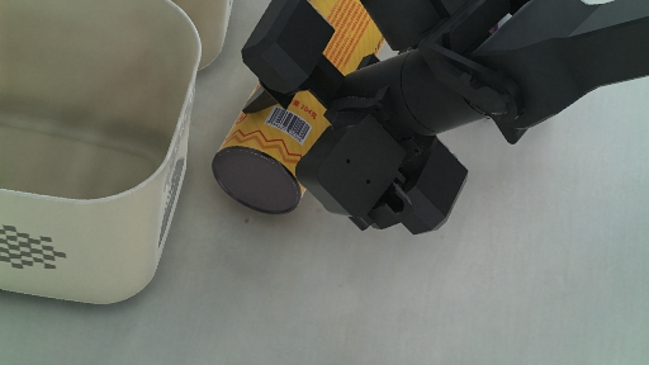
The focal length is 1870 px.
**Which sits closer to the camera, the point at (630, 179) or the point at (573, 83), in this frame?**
The point at (573, 83) is closer to the camera.

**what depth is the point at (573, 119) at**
Somewhere near 1.41 m.

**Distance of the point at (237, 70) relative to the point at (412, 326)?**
0.25 m or so.

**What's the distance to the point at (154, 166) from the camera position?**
The point at (154, 166) sits about 1.36 m away.

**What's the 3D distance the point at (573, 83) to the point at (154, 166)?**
My estimate is 0.39 m.

